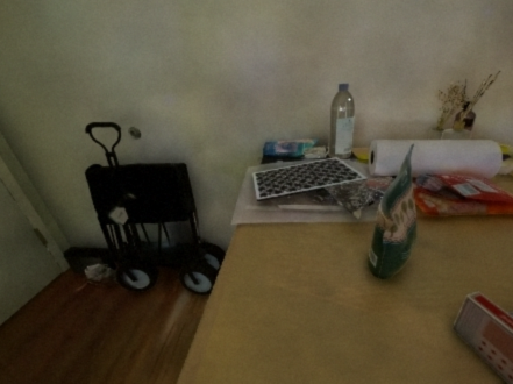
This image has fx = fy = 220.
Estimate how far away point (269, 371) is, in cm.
26.1
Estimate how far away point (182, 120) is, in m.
1.01
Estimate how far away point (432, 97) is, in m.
0.81
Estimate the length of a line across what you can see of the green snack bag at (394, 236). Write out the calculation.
True span ≈ 19.4 cm
Opposite edges: (384, 279), (411, 165)
Span in the image = √((411 − 384)² + (279 − 165)²) = 117 px
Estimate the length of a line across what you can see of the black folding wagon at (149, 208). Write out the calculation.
True span ≈ 51.2 cm
Opposite edges: (100, 223), (192, 195)
Span in the image = √((192 − 100)² + (223 − 195)²) = 96 px
